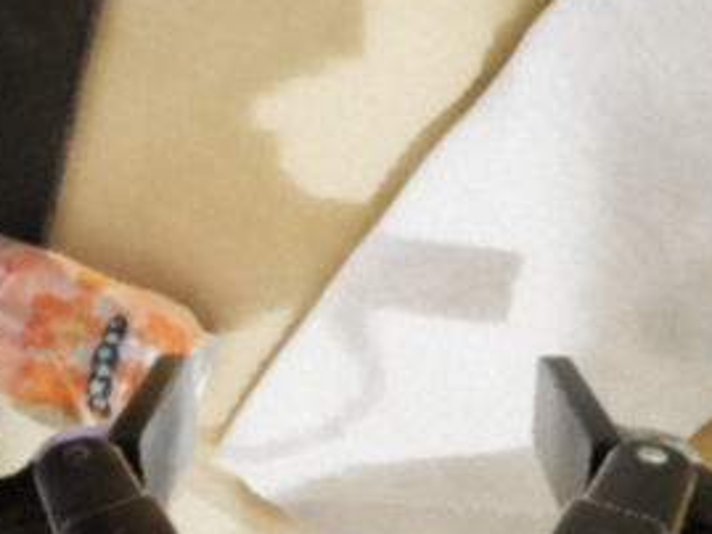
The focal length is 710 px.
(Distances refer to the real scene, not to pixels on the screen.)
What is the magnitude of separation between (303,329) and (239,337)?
0.162ft

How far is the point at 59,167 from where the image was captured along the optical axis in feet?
0.989

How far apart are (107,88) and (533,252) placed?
178 mm

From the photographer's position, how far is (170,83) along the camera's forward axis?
26.8cm

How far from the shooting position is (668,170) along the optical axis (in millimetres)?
183

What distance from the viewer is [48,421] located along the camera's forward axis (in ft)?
0.972

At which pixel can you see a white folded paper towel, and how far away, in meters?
[607,183], 0.193 meters

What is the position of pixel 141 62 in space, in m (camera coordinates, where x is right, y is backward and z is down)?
(-0.081, -0.268, -0.078)

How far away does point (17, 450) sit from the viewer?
0.383m

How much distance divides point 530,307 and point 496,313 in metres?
0.012

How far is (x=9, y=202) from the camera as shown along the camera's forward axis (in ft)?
1.052

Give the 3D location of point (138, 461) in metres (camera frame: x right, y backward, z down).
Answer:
(-0.036, -0.118, 0.032)

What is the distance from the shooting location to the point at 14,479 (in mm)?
113

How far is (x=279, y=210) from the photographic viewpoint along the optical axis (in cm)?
27.9
